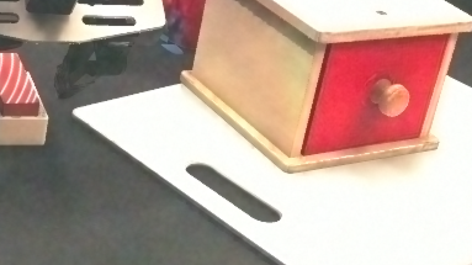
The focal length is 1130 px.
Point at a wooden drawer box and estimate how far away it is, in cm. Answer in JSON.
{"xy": [312, 75], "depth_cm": 76.2}
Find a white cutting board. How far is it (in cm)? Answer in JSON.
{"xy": [362, 221], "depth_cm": 74.2}
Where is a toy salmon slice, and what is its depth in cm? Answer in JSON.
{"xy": [14, 93], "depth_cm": 75.1}
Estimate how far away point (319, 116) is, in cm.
78.2
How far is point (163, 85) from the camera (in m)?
0.885
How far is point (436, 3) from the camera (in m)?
0.839
